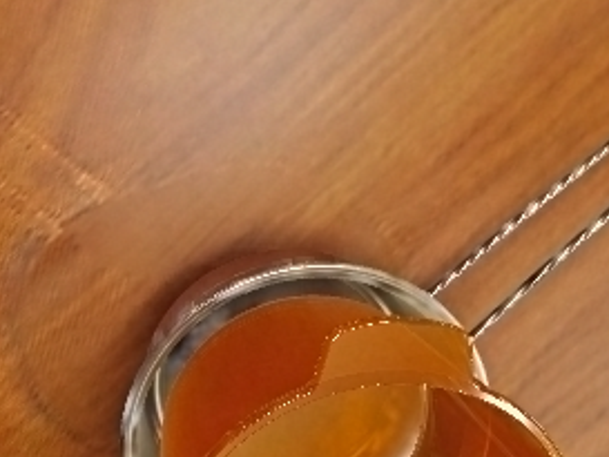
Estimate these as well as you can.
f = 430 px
Input: Has the silver pan at (322, 279) got more than 30 centimetres of space between it and the camera?
Output: nope
Input: I'd like to know which is nearer the camera: the point at (108, 446) or the point at (197, 7).
Output: That's the point at (197, 7).
Input: Length of the straight line joining the point at (108, 446) and the silver pan at (322, 279)?
Output: I'd say 8.9 centimetres.
Input: How far into the scene is the point at (155, 246), counting from the camera?
Output: 12.6 centimetres, roughly.
Input: what depth is the point at (163, 208) at
Output: 12.3 centimetres, roughly.
Input: Along the viewing direction, how far away is the point at (324, 21)?
Output: Its depth is about 12.4 centimetres.
Input: From where the camera sits, does the point at (538, 297) lie nearer than the point at (30, 310)?
Output: nope
